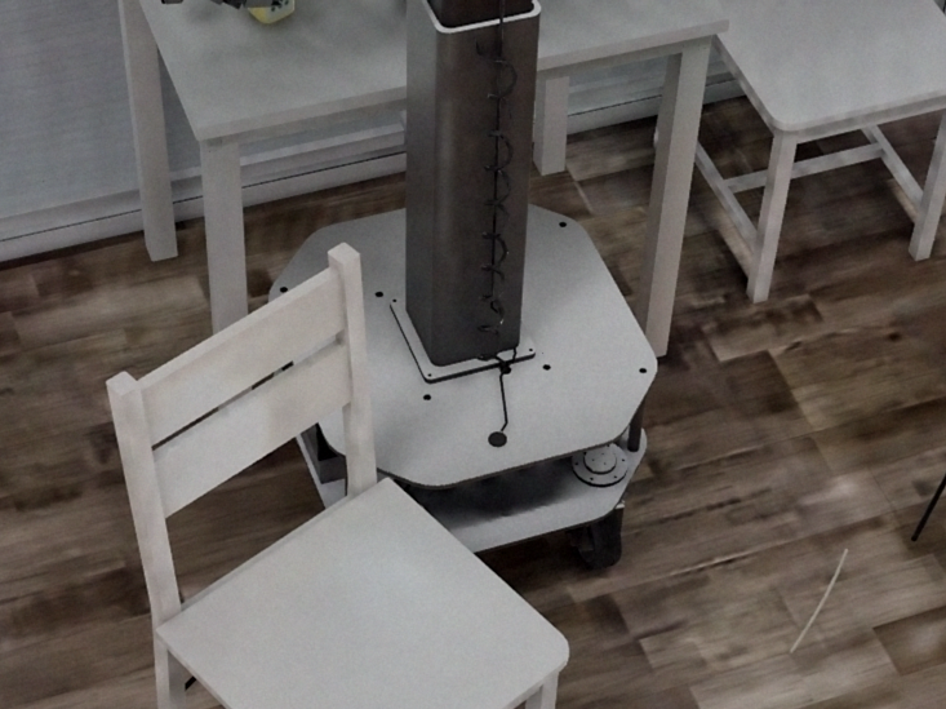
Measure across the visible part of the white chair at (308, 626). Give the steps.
Physical size ≈ 49.1 cm
Edges: (158, 707), (461, 544)
Apparent size = √((461 − 158)² + (707 − 544)²) = 344 px
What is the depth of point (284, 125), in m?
3.12
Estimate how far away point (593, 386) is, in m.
3.27
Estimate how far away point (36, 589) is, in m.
3.47
